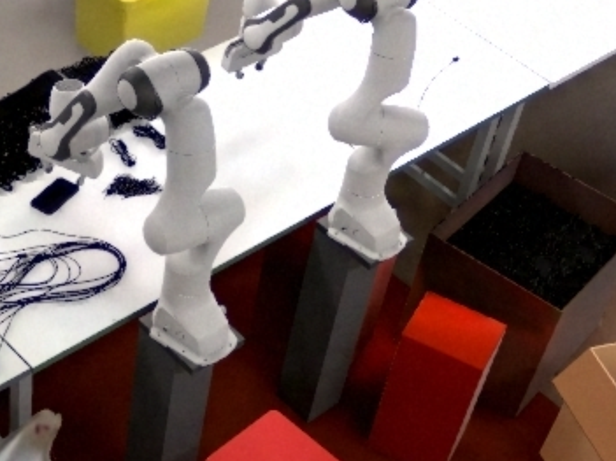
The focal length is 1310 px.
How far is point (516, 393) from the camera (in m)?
4.04
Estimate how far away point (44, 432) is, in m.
3.09
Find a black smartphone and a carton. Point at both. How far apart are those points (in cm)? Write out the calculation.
Black smartphone: pixel (50, 197), depth ≈ 347.6 cm
Carton: pixel (444, 337), depth ≈ 362.0 cm
Gap in the image plane ≈ 113.8 cm
Depth gap = 362.0 - 347.6 = 14.4 cm
Total distance = √(gap in the image plane² + depth gap²) = √(113.8² + 14.4²) = 114.7 cm
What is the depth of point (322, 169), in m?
3.70
